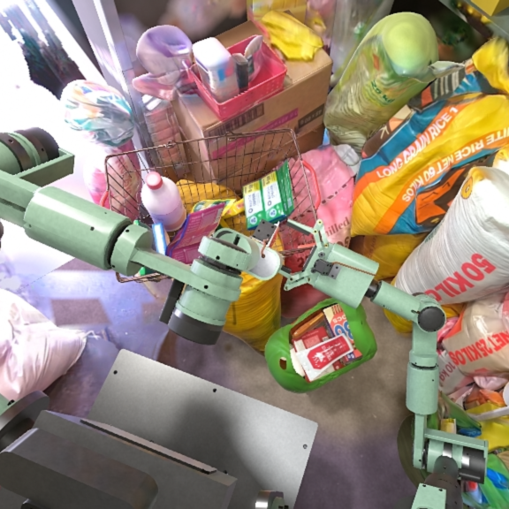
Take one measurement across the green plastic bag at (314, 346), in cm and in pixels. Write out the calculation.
Real span ≈ 30.9 cm
Opposite edges: (269, 371), (366, 319)
Apparent span = sqrt((366 - 269)^2 + (371 - 319)^2) = 110 px
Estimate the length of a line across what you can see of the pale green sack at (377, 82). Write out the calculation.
Real span ≈ 37.3 cm
Opposite edges: (326, 129), (434, 32)
Apparent span = sqrt((434 - 326)^2 + (129 - 32)^2) = 145 px
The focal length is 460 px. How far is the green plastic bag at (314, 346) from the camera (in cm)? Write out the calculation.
Distance = focal length * real span / apparent span = 460 * 30.9 / 110 = 129.2 cm
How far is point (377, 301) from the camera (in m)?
0.868
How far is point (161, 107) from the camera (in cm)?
125.2
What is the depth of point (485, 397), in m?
1.226
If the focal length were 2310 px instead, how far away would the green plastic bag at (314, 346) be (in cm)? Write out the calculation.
Distance = focal length * real span / apparent span = 2310 * 30.9 / 110 = 648.9 cm
